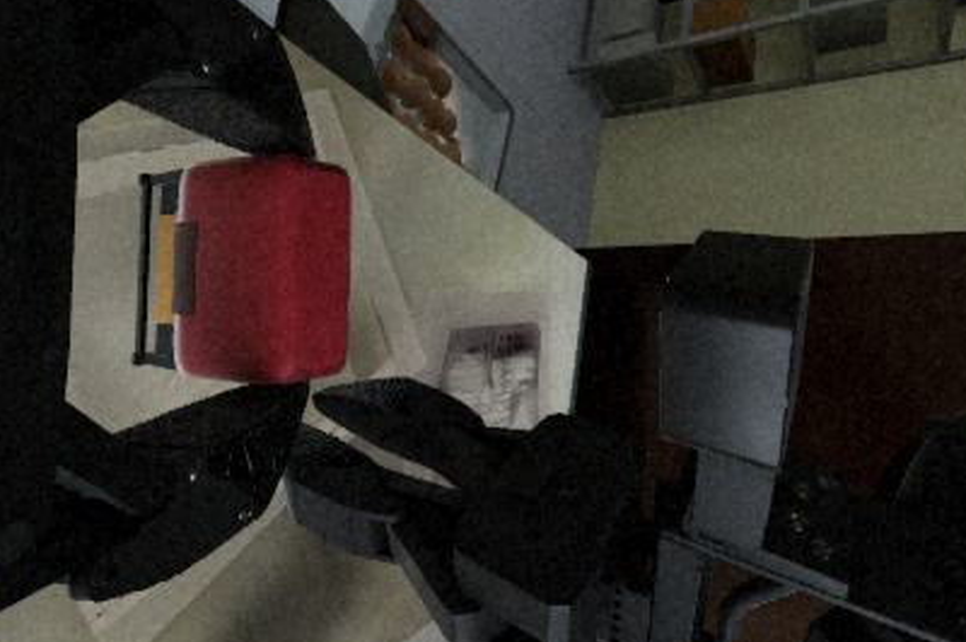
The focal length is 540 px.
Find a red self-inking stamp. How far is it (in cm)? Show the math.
Pixel: (266, 249)
Endpoints: (239, 383), (244, 156)
Size in pixels = sqrt((244 - 239)^2 + (383 - 156)^2) = 227 px
Physical size ≈ 6.7 cm
Distance from the camera = focal length * physical size / size in pixels = 540 * 6.7 / 227 = 15.9 cm
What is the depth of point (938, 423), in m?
0.212
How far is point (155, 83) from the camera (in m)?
0.120
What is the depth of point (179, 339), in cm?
17.3
